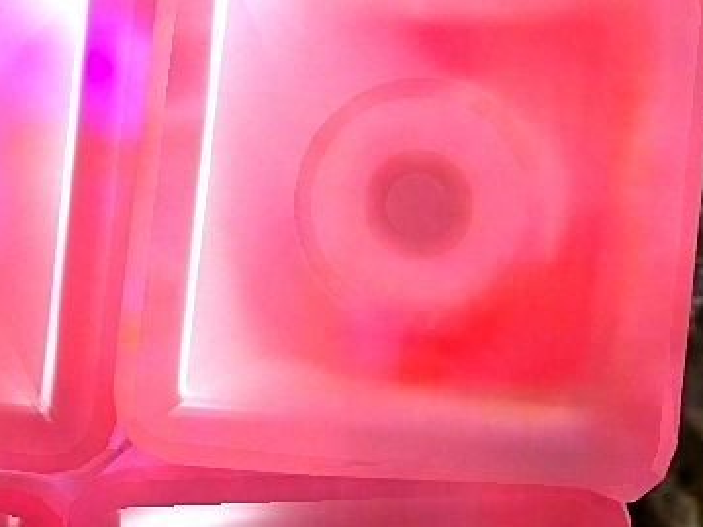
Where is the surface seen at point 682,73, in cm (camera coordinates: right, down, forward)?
(3.2, -1.9, 13.9)

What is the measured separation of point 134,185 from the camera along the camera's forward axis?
0.461ft

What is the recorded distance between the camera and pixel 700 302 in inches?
9.72

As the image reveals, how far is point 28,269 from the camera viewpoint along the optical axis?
5.43 inches

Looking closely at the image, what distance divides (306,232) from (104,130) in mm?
22

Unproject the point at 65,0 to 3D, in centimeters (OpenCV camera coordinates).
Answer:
(-2.8, -2.6, 13.8)

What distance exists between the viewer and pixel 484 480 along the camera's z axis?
140 millimetres

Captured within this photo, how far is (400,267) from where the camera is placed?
14.0 centimetres

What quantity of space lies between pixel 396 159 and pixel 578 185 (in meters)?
0.018

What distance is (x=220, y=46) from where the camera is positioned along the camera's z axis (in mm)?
137

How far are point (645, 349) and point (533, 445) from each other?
1.5 centimetres

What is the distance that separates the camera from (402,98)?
0.139 metres

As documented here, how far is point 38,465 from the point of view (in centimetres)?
14.0

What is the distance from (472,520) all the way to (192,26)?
56mm

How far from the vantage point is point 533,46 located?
138 mm

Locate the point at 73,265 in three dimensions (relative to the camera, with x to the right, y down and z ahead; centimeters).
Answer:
(-2.7, 0.0, 13.8)

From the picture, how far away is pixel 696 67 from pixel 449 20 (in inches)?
0.97
